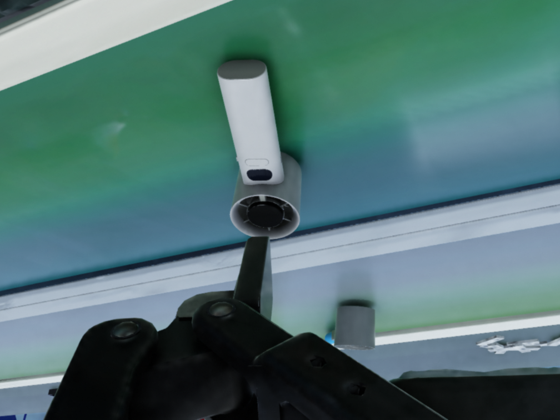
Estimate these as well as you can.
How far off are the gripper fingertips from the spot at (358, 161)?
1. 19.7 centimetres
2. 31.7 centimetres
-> 2
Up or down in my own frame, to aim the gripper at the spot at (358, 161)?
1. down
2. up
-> 1
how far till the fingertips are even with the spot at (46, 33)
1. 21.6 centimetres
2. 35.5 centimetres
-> 1
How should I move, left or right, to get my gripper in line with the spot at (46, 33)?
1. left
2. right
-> 1
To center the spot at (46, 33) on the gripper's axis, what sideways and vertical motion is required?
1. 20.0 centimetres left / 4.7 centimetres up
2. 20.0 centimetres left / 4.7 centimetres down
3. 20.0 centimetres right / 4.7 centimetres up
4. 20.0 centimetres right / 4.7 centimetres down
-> 1
